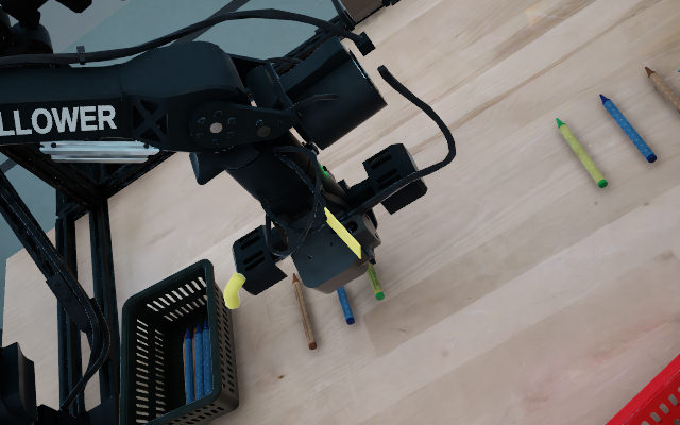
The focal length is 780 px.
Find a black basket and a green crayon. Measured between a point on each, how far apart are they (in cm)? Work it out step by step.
Black basket: at (223, 354), depth ≈ 74.2 cm
Green crayon: at (373, 274), depth ≈ 71.1 cm
Offset across the image ≈ 16.2 cm
Depth offset = 74.2 − 71.1 = 3.1 cm
Distance = √(offset across the image² + depth offset²) = √(16.2² + 3.1²) = 16.5 cm
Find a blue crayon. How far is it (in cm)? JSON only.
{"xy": [201, 363], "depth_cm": 77.3}
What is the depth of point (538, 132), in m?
0.73
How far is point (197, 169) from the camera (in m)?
0.58
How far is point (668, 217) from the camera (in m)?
0.62
